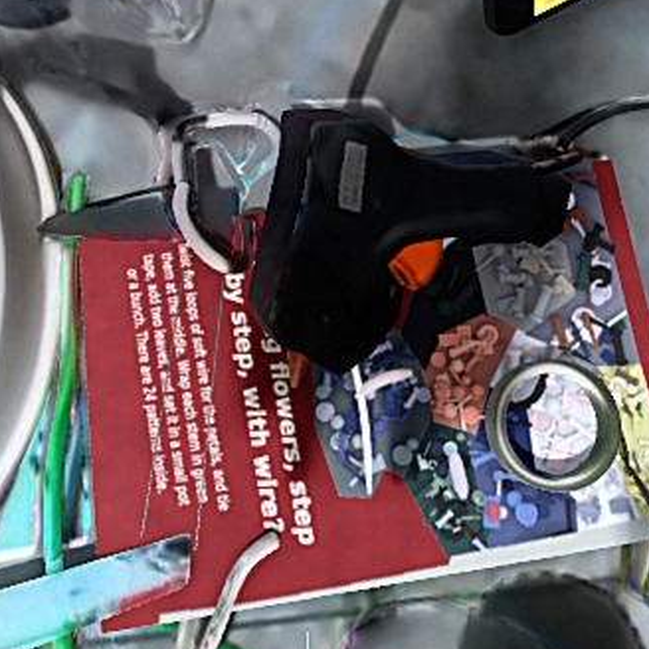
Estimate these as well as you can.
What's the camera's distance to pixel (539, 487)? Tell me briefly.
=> It's about 24.4 cm away.
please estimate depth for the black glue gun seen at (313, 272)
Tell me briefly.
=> It's about 23.3 cm away.
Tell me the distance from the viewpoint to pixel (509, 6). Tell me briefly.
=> The camera is 25.7 cm from pixel (509, 6).
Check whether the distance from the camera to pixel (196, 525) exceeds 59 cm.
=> No.
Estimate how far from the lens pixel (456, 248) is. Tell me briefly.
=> Maybe 26.1 cm.
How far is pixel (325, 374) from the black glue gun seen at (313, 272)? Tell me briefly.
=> About 4.8 cm, straight-line.
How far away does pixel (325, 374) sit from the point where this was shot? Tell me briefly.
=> About 25.6 cm from the camera.
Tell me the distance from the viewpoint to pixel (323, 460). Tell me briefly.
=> It's about 25.4 cm away.
